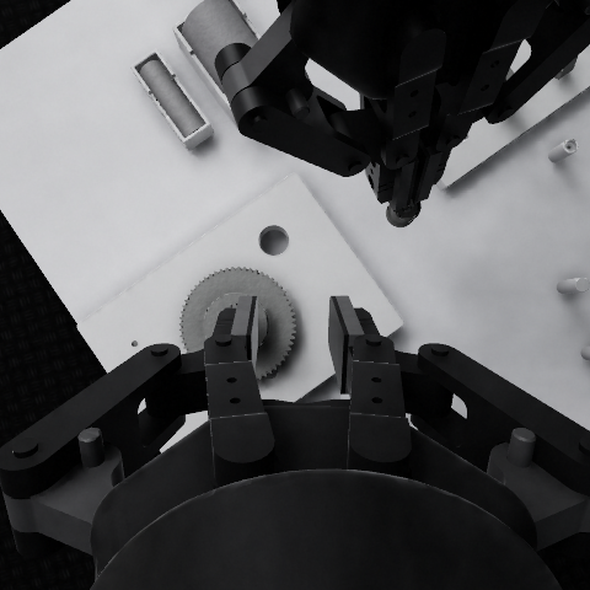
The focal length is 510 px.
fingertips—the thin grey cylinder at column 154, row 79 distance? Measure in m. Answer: 0.181
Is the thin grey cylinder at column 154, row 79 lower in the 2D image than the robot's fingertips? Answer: no
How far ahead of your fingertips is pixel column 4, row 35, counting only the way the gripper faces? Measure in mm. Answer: 175
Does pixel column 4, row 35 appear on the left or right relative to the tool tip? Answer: left
